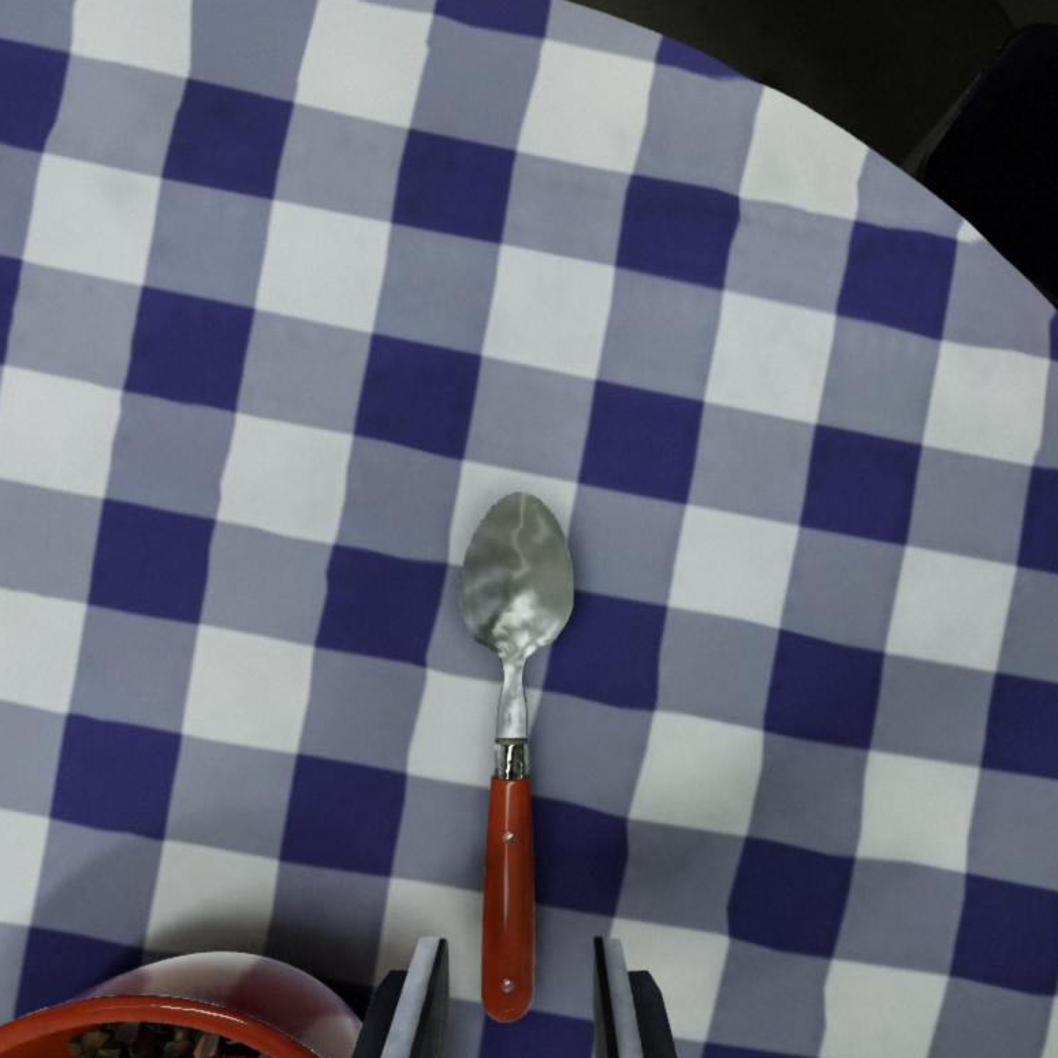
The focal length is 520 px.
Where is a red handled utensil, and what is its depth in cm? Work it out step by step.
Position in the image: (499, 610)
Endpoints: (516, 492), (516, 1021)
Apparent size = 1021 - 492 = 529 px
Real size ≈ 19.0 cm
Distance from the camera = focal length · real size / apparent size = 520 · 19.0 / 529 = 18.7 cm
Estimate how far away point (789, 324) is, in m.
0.203
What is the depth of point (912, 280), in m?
0.204
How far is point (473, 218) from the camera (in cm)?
20.1
